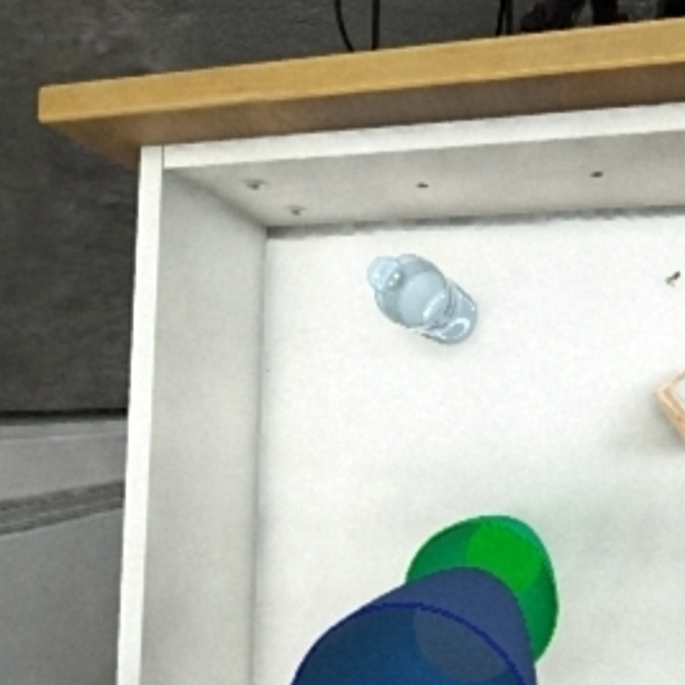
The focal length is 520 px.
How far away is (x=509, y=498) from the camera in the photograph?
31.0cm

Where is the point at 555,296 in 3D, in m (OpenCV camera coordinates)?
(0.143, -0.029, 0.312)

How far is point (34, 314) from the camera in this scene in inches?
61.93

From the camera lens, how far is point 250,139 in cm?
31.3

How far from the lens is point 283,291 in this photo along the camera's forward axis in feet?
1.327

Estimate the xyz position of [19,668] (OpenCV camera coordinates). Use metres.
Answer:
(-0.178, 0.205, 0.388)

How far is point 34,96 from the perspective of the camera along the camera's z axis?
1.661 metres

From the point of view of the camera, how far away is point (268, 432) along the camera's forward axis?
39.6 centimetres

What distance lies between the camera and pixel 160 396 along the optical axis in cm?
32.6

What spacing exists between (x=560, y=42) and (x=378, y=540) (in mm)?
302

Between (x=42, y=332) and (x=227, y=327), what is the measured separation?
1315mm

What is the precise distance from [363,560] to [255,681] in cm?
11.3

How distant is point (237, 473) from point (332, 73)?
0.247 metres

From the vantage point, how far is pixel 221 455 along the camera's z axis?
14.33 inches
